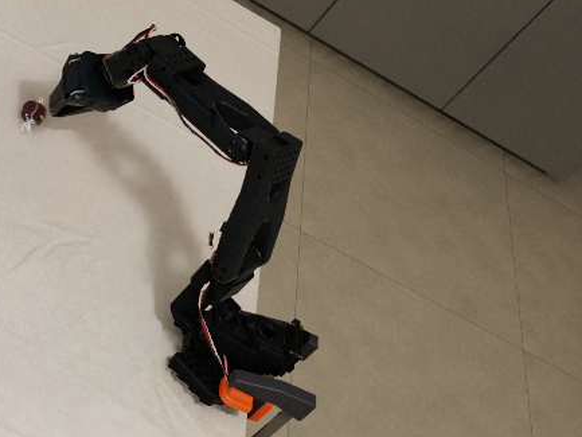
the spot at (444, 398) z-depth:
9.3 ft
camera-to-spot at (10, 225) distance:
4.4 ft
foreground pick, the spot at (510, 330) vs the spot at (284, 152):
The spot at (284, 152)
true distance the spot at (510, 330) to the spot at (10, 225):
6.5 ft
